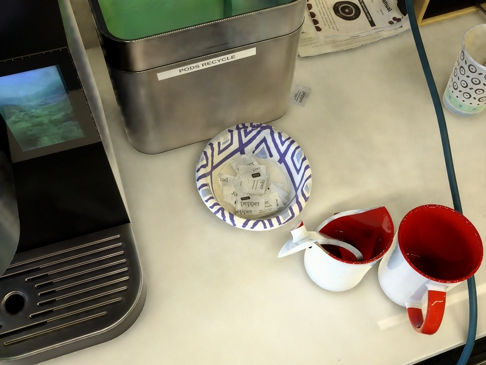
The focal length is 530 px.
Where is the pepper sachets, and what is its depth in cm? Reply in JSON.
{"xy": [237, 185], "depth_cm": 70.0}
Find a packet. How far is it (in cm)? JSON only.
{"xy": [245, 158], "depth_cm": 72.2}
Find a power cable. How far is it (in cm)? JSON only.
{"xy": [447, 158], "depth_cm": 62.8}
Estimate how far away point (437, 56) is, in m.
0.835
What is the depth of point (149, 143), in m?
0.703
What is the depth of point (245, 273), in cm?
64.4
